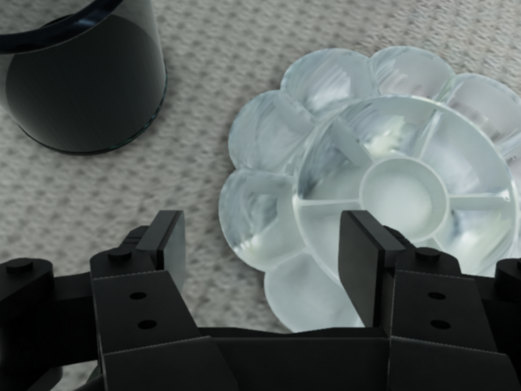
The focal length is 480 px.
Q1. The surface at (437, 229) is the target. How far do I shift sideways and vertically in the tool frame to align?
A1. 8 cm to the right; 2 cm down

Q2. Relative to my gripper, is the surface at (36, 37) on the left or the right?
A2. left

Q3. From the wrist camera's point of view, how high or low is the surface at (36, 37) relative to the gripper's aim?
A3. 6 cm up

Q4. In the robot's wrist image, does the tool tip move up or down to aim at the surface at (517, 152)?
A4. up

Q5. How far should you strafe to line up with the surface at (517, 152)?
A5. 13 cm to the right

